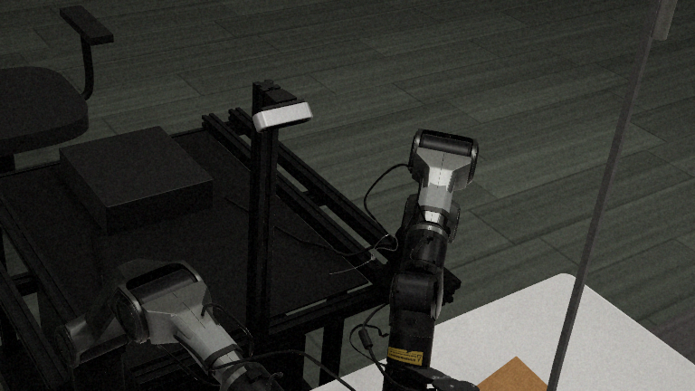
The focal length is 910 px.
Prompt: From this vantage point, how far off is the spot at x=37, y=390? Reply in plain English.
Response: From the lens, the spot at x=37, y=390 is about 2.09 m away.

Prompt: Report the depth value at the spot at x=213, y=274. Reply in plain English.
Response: The spot at x=213, y=274 lies at roughly 1.71 m from the camera.

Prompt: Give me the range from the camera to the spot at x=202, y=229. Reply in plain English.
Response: The z-distance from the camera to the spot at x=202, y=229 is 1.83 m.

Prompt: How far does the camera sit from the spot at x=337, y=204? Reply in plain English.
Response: In camera coordinates, the spot at x=337, y=204 has a depth of 1.91 m.

